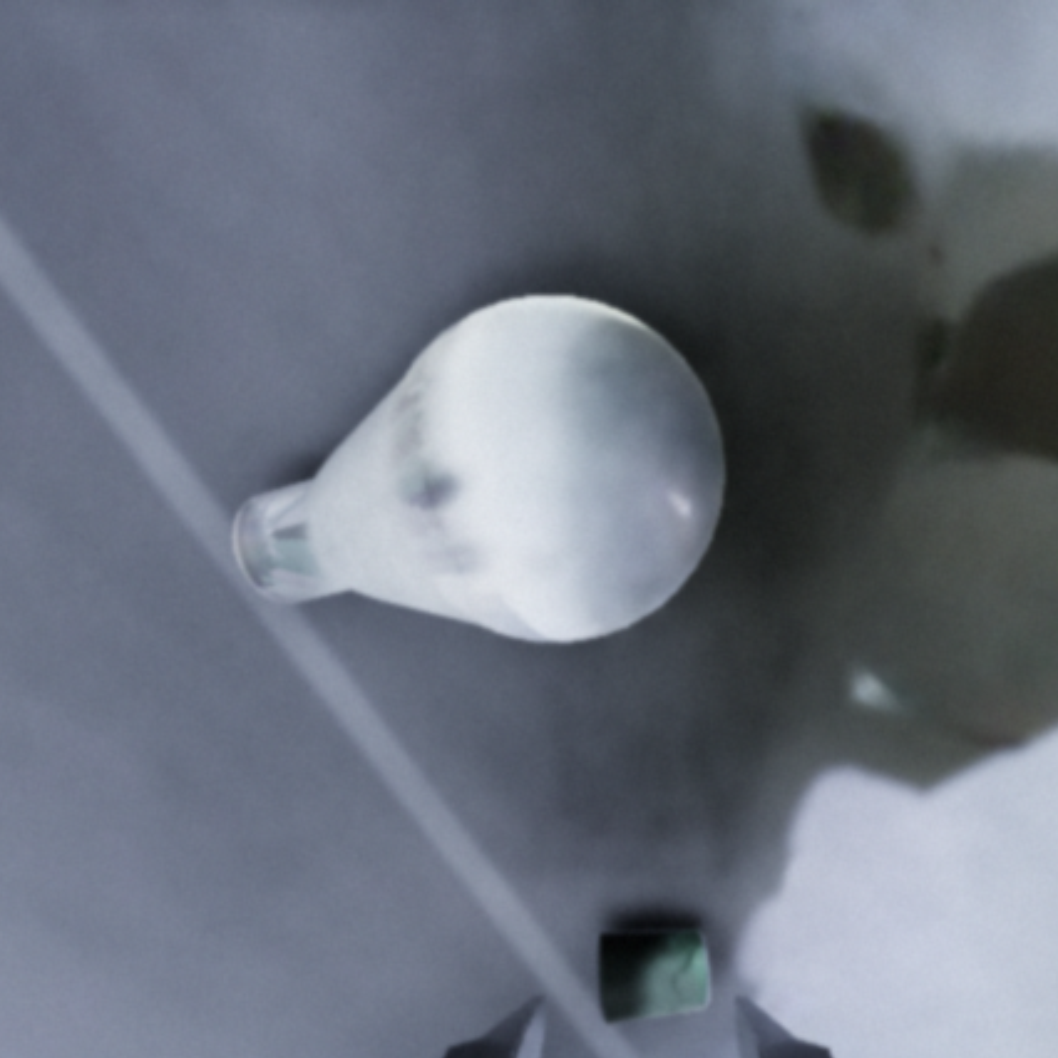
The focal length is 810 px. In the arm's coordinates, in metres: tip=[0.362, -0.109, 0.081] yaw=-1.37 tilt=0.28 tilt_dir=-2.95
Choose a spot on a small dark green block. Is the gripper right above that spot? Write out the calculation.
Small dark green block: at (651, 987)
Where the gripper would land: (640, 970)
Offset right in the picture ≈ 0.002 m
Offset up in the picture ≈ -0.004 m
Picture right, in the arm's axes = (cos(yaw), sin(yaw)) = (cos(-1.37), sin(-1.37)) = (0.199, -0.980)
Picture up, in the arm's axes = (-sin(yaw), cos(yaw)) = (0.980, 0.199)
Move = offset right × picture right + offset up × picture up = 0.002 × (0.199, -0.980) + (-0.004) × (0.980, 0.199) = (-0.004, -0.003) m
Target = tip + move = (0.362, -0.109) + (-0.004, -0.003) = (0.358, -0.112) m
Length of the move = √((-0.004)² + (-0.003)²) = 0.005 m
Lined up (within 0.02 m)? 0.005 < 0.02, so yes
